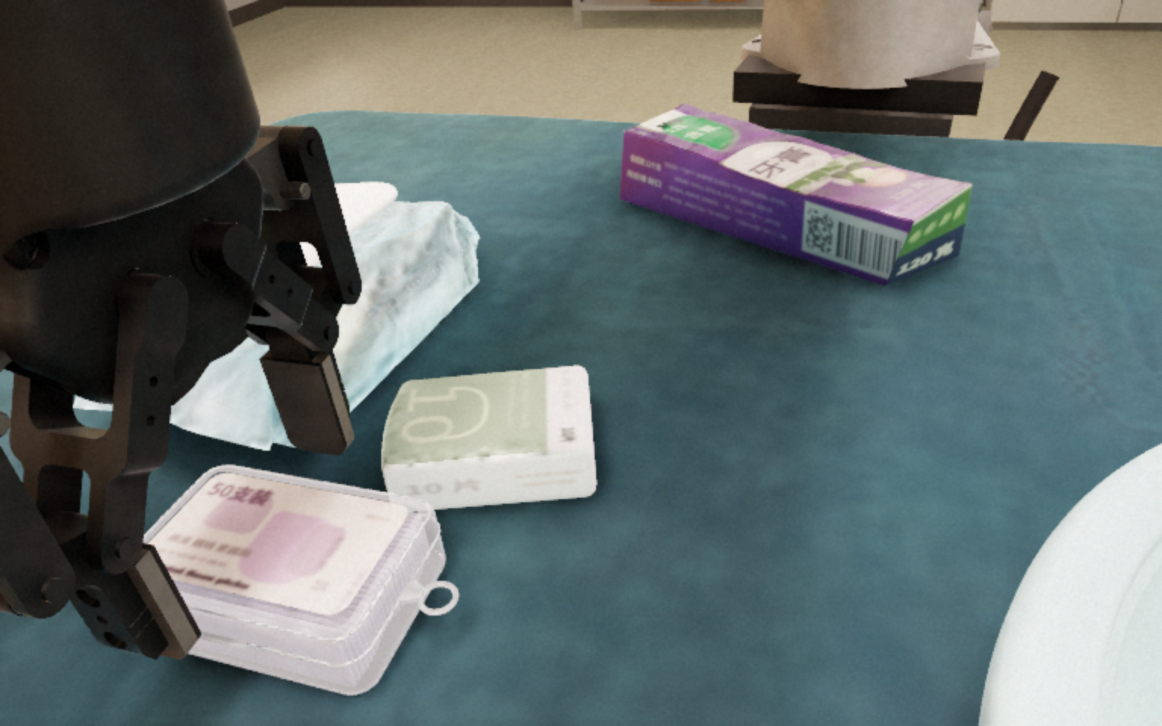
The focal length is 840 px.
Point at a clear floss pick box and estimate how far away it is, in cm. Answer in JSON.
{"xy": [235, 546], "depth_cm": 25.3}
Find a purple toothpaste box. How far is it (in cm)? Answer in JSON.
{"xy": [866, 226], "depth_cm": 38.7}
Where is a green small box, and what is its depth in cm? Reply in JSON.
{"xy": [463, 448], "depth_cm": 28.4}
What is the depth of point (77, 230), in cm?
17.5
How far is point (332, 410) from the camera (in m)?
0.273
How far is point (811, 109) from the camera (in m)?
0.614
